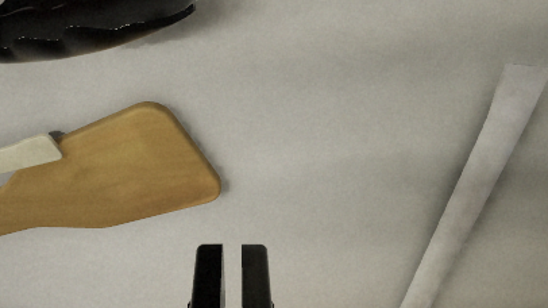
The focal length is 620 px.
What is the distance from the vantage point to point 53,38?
0.638ft

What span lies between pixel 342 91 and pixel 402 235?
8.8cm

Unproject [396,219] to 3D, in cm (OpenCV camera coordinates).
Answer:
(5.3, 2.9, 27.7)

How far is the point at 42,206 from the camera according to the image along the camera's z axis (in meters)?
0.275

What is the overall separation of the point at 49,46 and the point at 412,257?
19.4cm

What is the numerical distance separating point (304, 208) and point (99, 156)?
91 millimetres

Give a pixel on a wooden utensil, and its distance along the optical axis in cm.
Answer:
[97, 161], 25.3 cm

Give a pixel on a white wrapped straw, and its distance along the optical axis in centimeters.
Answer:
[463,203], 25.6 centimeters

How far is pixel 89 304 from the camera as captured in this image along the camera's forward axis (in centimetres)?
34.3

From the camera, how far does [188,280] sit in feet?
1.049

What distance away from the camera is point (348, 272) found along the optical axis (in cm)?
30.6

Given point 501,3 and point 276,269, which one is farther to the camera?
point 276,269

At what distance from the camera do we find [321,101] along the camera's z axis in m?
0.233

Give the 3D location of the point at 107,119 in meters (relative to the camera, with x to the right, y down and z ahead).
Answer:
(-0.064, -0.013, 0.239)

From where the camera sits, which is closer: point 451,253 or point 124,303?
point 451,253

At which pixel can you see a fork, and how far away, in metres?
(39,145), 0.245 metres

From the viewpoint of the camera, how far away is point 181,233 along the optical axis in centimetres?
29.2

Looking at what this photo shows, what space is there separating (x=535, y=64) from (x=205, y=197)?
13.5cm

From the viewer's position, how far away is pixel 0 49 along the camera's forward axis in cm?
17.4
